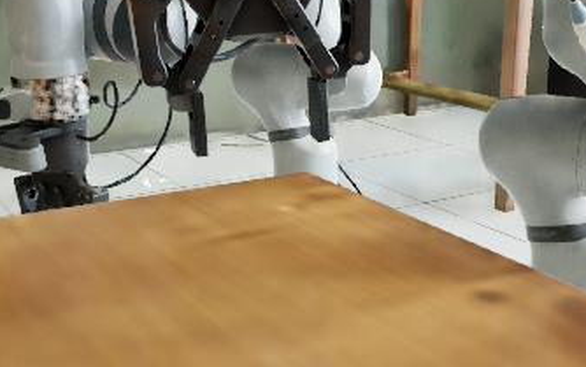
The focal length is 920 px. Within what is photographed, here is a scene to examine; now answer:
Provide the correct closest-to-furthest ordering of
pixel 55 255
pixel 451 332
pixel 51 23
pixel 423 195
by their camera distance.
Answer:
pixel 451 332
pixel 55 255
pixel 51 23
pixel 423 195

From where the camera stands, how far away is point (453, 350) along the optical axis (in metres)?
0.226

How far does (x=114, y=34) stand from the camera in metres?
1.042

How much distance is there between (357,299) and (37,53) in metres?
0.835

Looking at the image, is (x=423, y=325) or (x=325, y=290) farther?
(x=325, y=290)

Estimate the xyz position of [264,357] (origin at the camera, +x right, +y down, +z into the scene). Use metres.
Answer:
(-0.007, 0.042, 0.222)

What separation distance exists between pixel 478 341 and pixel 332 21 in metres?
1.278

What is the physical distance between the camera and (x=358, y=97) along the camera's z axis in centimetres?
149.5

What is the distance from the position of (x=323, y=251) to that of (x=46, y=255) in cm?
8.8

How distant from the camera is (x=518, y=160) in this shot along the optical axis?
1.032 m

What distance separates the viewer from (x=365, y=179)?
2228 millimetres

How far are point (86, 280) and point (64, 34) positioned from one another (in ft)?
2.611

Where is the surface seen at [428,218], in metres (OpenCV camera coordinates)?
(0.284, 0.073, 1.931)

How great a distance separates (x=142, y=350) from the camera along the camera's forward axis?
22.5cm

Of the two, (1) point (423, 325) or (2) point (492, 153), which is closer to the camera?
(1) point (423, 325)

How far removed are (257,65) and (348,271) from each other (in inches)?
49.75

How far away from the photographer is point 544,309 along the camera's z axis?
0.250m

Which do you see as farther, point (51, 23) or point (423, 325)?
point (51, 23)

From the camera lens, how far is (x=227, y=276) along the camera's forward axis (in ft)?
0.894

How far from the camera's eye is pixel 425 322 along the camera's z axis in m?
0.242

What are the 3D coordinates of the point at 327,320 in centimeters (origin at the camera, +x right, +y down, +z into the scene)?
(0.9, 3.6, 24.3)

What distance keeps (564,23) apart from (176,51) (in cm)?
51.0

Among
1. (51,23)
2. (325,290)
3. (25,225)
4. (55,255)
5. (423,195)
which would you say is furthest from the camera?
(423,195)
